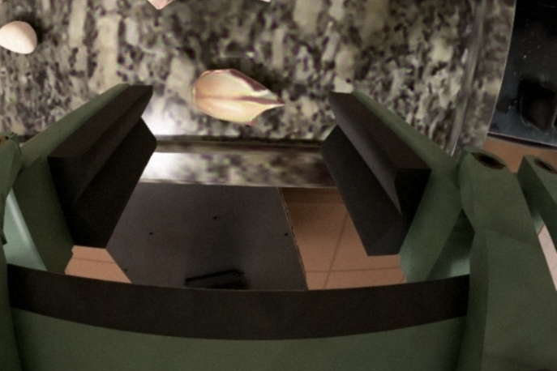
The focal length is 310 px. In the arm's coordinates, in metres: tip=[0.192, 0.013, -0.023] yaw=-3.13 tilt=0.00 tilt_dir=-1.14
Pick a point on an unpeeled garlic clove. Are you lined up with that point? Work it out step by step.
Unpeeled garlic clove: pixel (239, 100)
Where the gripper would land: (240, 97)
Gap right in the picture ≈ 0.000 m
Gap up in the picture ≈ -0.001 m
Picture right, in the arm's axes = (cos(yaw), sin(yaw)) = (cos(-3.13), sin(-3.13)) = (-1.000, -0.012)
Picture up, in the arm's axes = (-sin(yaw), cos(yaw)) = (0.012, -1.000)
Move = gap right · picture right + gap up · picture up = 0.000 · (-1.000, -0.012) + (-0.001) · (0.012, -1.000) = (0.000, 0.001) m
Target = tip + move = (0.192, 0.013) + (0.000, 0.001) = (0.192, 0.014) m
Distance to move = √(0.000² + 0.001²) = 0.001 m
Lined up (within 0.02 m)? 0.001 < 0.02, so yes
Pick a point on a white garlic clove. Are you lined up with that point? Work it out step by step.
White garlic clove: pixel (20, 42)
Where the gripper would land: (240, 97)
Gap right in the picture ≈ -0.100 m
Gap up in the picture ≈ 0.027 m
Picture right, in the arm's axes = (cos(yaw), sin(yaw)) = (cos(-3.13), sin(-3.13)) = (-1.000, -0.012)
Picture up, in the arm's axes = (-sin(yaw), cos(yaw)) = (0.012, -1.000)
Move = gap right · picture right + gap up · picture up = -0.100 · (-1.000, -0.012) + 0.027 · (0.012, -1.000) = (0.100, -0.026) m
Target = tip + move = (0.192, 0.013) + (0.100, -0.026) = (0.292, -0.013) m
Distance to move = √(0.100² + (-0.026)²) = 0.103 m
Lined up (within 0.02 m)? 0.103 ≥ 0.02, so no
